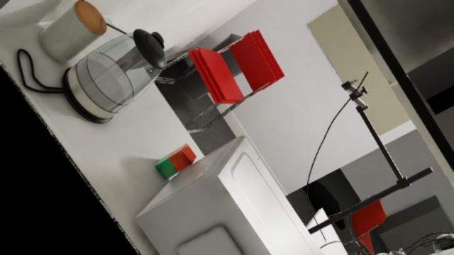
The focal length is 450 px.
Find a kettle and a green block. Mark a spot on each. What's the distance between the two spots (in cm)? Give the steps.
Kettle: at (95, 91), depth ≈ 105.7 cm
Green block: at (169, 171), depth ≈ 124.6 cm
Difference across the image ≈ 25.8 cm
Depth difference = 124.6 - 105.7 = 18.9 cm
Total distance = sqrt(difference across the image^2 + depth difference^2) = sqrt(25.8^2 + 18.9^2) = 32.0 cm
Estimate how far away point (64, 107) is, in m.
1.06
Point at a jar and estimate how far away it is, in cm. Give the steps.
Position in the image: (64, 41)
Edge pixels: (55, 20), (82, 51)
Apparent span = sqrt((82 - 55)^2 + (51 - 20)^2) = 41 px
Actual span ≈ 9.6 cm
Depth = focal length * actual span / apparent span = 450 * 9.6 / 41 = 105.4 cm
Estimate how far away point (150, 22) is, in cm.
200.7
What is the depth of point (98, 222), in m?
1.01
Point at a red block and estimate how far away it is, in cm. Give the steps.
Position in the image: (179, 158)
Edge pixels: (173, 165), (192, 150)
Apparent span = sqrt((192 - 173)^2 + (165 - 150)^2) = 24 px
Actual span ≈ 6.7 cm
Depth = focal length * actual span / apparent span = 450 * 6.7 / 24 = 125.6 cm
